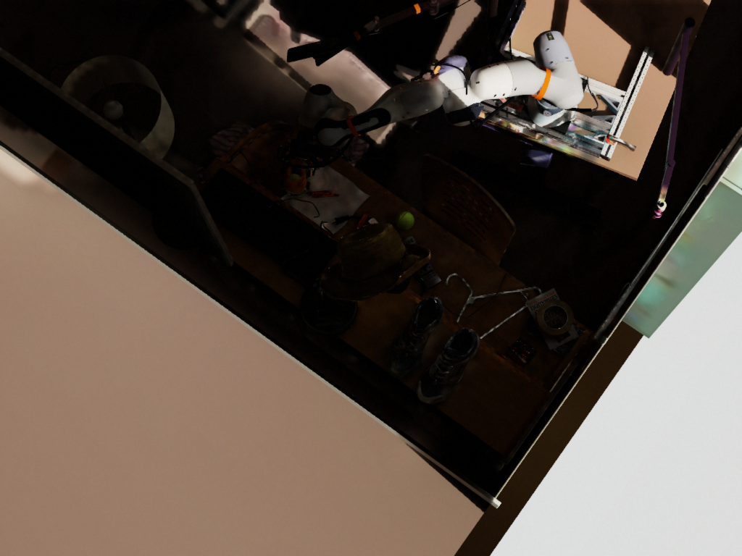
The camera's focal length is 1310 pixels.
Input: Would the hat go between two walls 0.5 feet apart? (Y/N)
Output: N
